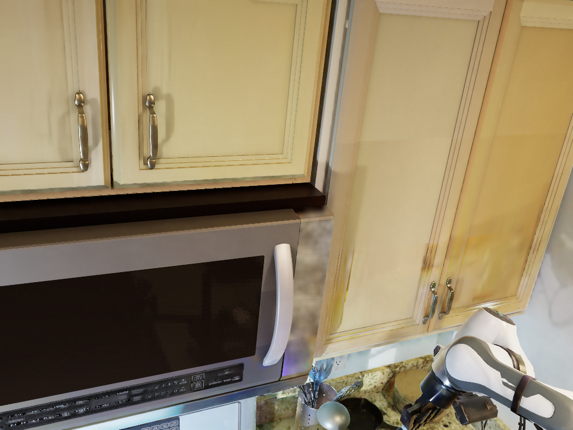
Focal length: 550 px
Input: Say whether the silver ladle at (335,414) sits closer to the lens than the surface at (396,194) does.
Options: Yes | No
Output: No
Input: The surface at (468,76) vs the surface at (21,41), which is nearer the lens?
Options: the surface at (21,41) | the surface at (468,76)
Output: the surface at (21,41)
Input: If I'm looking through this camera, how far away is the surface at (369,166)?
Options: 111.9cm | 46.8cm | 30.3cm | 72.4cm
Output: 111.9cm
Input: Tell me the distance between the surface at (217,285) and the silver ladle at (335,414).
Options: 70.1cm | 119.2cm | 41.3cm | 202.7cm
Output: 70.1cm
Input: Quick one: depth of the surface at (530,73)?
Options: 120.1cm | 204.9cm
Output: 120.1cm
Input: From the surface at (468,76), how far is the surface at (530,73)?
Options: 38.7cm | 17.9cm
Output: 17.9cm
